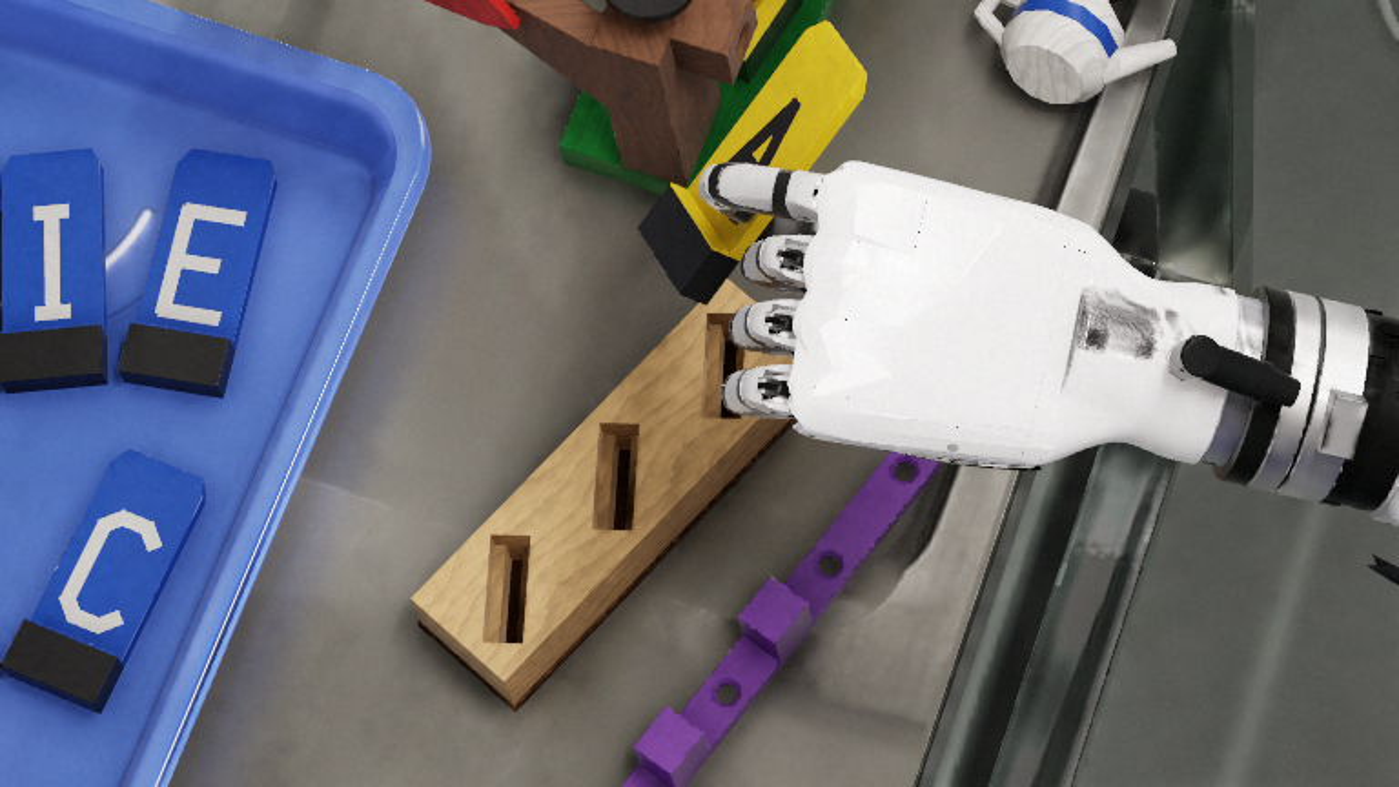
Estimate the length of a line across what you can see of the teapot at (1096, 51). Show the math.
Actual span ≈ 6.1 cm
Opposite edges: (1000, 51), (1176, 51)
Span in pixels = 1176 − 1000 = 176 px
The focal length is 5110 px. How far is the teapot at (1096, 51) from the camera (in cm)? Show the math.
Distance = focal length × actual span ÷ span in pixels = 5110 × 6.1 ÷ 176 = 177.1 cm
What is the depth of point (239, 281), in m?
1.777
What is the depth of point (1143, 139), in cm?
179.9
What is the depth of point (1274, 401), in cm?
146.6
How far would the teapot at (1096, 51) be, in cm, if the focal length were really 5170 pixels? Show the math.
Distance = focal length × actual span ÷ span in pixels = 5170 × 6.1 ÷ 176 = 179.2 cm
